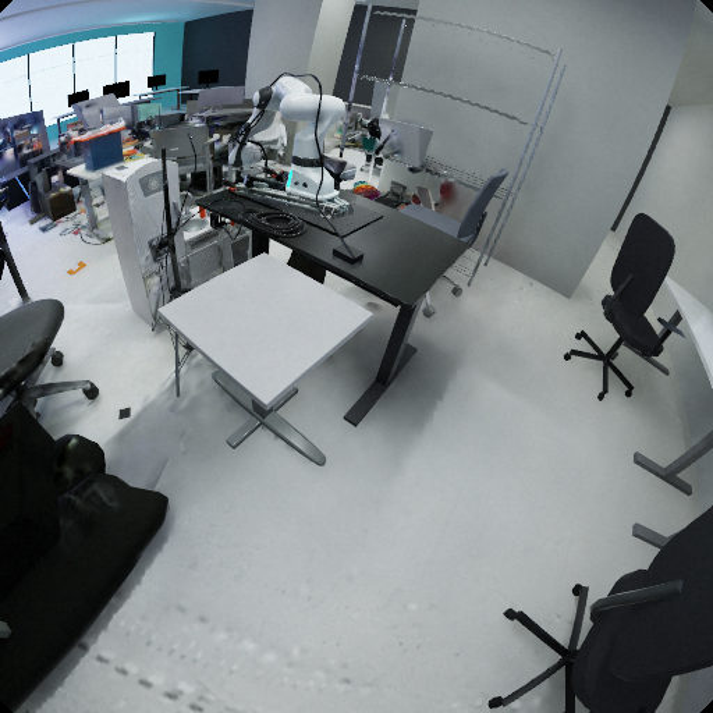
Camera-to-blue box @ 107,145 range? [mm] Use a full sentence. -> From where the picture was taken, the blue box @ 107,145 is about 1714 mm away.
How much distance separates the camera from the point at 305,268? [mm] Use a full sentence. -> From the lens, the point at 305,268 is about 1578 mm away.
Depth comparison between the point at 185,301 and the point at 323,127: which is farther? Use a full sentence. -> From the camera's viewpoint, the farther of the point at 185,301 and the point at 323,127 is the point at 323,127.
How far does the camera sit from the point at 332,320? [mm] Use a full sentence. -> The estimated depth of the point at 332,320 from the camera is 910 mm.
